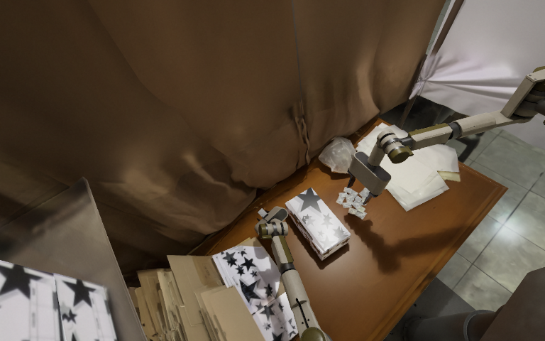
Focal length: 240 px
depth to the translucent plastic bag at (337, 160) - 123.1cm
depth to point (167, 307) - 79.7cm
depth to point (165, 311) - 78.0cm
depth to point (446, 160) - 123.1cm
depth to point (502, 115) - 70.3cm
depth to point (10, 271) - 28.9cm
